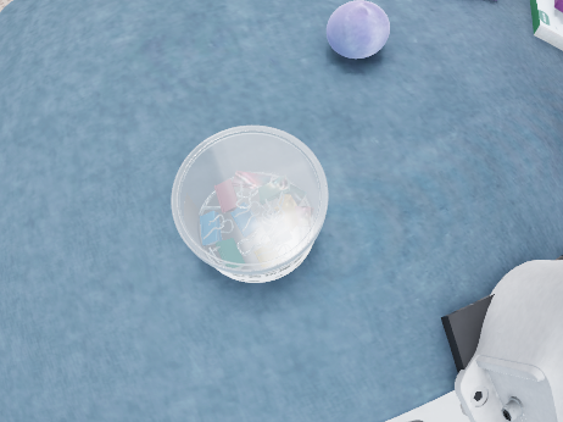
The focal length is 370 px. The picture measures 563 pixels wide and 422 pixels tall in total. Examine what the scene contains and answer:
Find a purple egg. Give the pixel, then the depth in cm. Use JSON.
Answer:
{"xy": [372, 32], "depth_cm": 31.4}

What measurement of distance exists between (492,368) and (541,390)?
1.87 inches

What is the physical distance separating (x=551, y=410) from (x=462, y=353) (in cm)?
8.9

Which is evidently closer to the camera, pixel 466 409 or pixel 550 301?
pixel 550 301

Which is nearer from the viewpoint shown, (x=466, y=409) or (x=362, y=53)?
(x=466, y=409)

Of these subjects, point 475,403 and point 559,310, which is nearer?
point 559,310

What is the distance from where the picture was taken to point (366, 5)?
311 millimetres

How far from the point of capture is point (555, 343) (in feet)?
0.548

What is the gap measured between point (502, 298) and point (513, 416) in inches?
3.63

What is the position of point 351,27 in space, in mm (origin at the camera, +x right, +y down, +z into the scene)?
(68, -171, 312)

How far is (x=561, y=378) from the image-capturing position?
0.156 m

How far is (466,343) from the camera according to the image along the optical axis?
9.73 inches

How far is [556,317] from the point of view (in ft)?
0.579

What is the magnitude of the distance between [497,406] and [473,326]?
0.231ft

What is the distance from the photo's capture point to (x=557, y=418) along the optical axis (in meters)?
0.157

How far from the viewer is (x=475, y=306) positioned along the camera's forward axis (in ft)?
0.841

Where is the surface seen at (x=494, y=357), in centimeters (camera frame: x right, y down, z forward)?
(15.1, 10.5, 21.7)

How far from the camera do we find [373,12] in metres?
0.310
